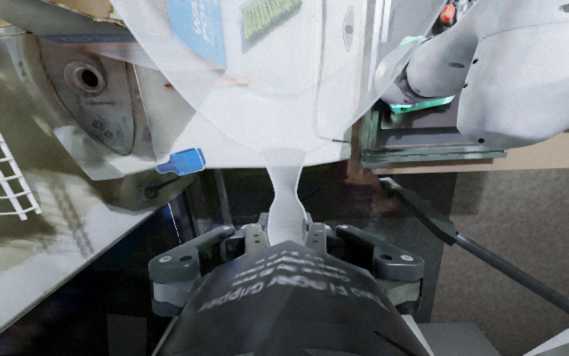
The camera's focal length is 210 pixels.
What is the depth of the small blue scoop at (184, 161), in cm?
56.7
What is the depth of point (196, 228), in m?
1.652
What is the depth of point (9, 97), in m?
0.550
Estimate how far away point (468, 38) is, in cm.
30.2
